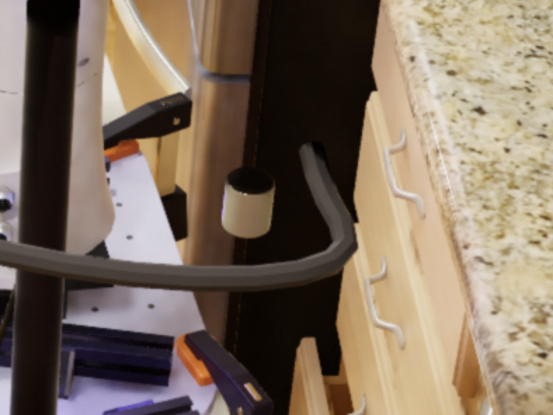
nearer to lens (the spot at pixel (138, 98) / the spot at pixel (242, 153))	spot at pixel (242, 153)
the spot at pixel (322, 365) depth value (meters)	2.73
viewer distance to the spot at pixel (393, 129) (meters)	2.32
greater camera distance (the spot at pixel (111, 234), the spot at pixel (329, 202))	spot at pixel (111, 234)
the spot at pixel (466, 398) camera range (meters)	2.10
